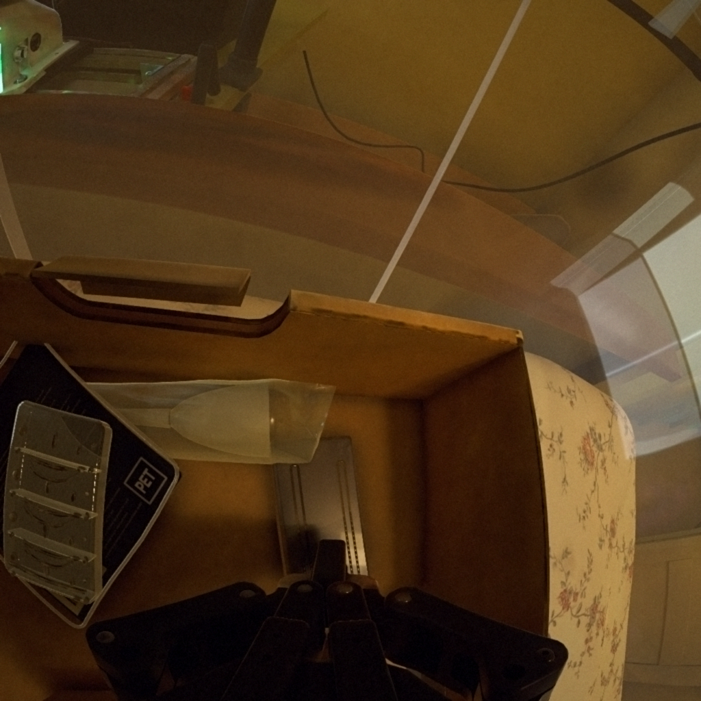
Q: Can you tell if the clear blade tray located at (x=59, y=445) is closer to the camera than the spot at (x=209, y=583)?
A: Yep.
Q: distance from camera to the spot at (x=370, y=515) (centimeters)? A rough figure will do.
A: The depth is 18 centimeters.
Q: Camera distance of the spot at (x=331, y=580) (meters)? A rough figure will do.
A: Approximately 0.10 meters.
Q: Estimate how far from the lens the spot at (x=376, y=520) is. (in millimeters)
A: Looks like 180 millimeters.
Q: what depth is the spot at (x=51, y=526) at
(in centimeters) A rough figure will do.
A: I'd say 9 centimeters.
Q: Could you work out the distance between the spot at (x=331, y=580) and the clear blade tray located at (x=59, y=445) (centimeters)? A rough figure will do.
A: 12 centimeters or so.
